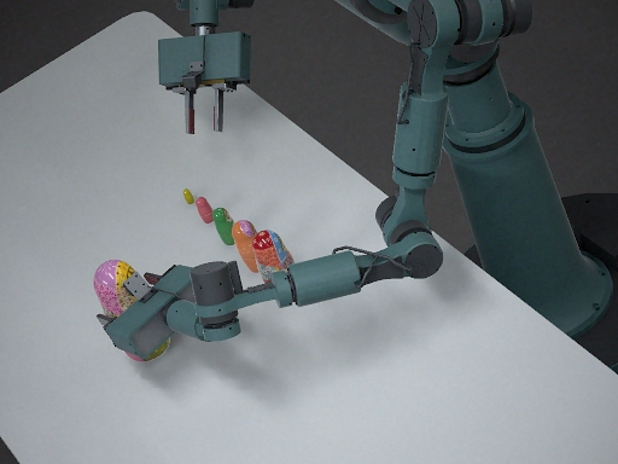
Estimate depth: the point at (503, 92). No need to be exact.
3.0 metres

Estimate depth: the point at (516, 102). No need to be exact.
3.1 metres

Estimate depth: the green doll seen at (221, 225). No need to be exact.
2.9 metres

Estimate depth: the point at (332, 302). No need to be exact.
2.8 metres

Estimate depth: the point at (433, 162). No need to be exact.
2.5 metres

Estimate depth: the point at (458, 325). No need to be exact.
2.6 metres

